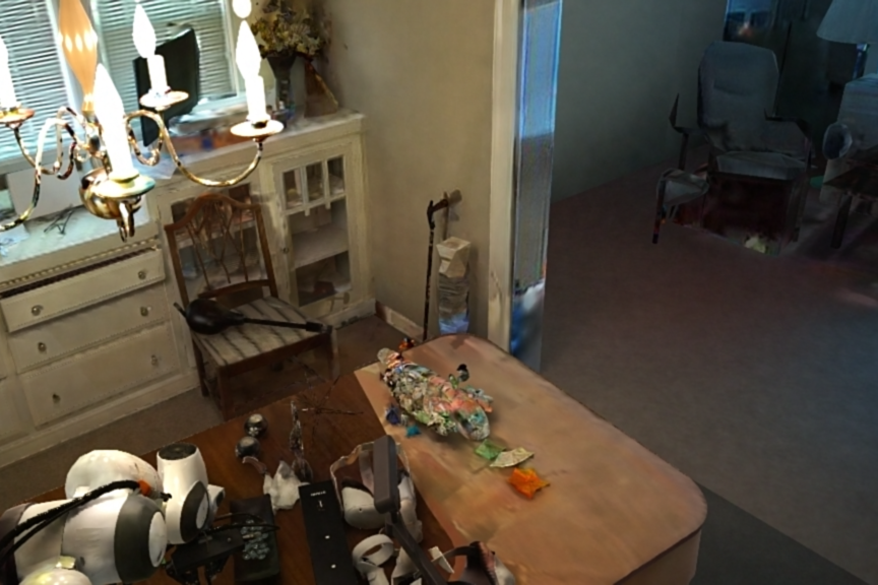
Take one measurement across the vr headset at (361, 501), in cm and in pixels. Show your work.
Physical size ≈ 19.2 cm
Edges: (351, 454), (368, 529)
Size in the image = sqrt((368 - 351)^2 + (529 - 454)^2) = 77 px
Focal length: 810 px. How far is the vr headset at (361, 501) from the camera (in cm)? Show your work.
Distance = focal length * physical size / size in the image = 810 * 19.2 / 77 = 202.0 cm
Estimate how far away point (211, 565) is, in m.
1.62
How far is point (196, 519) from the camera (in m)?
1.40
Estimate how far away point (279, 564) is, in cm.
178.2
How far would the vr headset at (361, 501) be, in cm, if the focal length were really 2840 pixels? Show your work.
Distance = focal length * physical size / size in the image = 2840 * 19.2 / 77 = 708.2 cm
